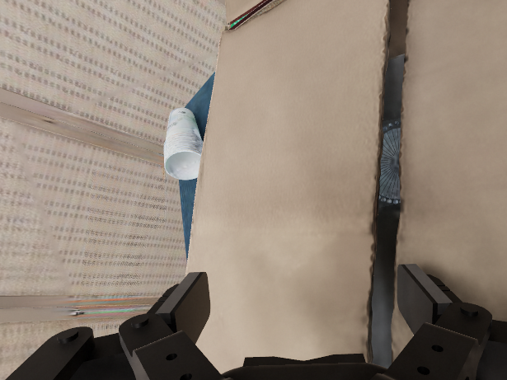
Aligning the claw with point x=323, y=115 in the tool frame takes 1 centimeter right and 8 centimeters up.
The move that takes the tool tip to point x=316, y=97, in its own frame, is 1 centimeter right, 9 centimeters up and 6 centimeters forward.
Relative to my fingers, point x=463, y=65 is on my right.
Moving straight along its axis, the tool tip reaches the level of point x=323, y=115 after 5 centimeters.
